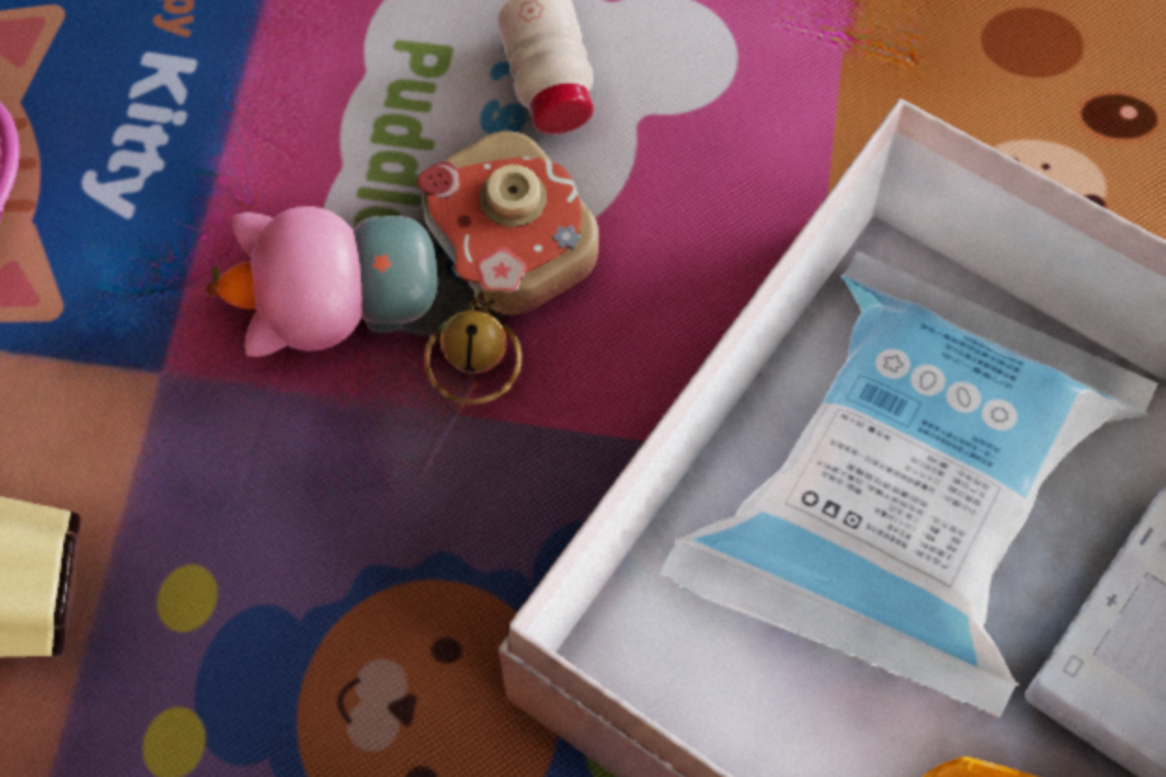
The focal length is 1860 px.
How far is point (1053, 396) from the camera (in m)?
0.517
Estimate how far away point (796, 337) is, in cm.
58.1
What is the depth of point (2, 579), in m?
0.526
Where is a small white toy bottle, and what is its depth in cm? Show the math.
Location: (538, 19)
Opposite edges: (506, 56), (582, 34)
Span in pixels = √((582 - 506)² + (56 - 34)²) = 79 px
Actual span ≈ 2.6 cm
Depth = focal length × actual span / span in pixels = 1860 × 2.6 / 79 = 61.2 cm
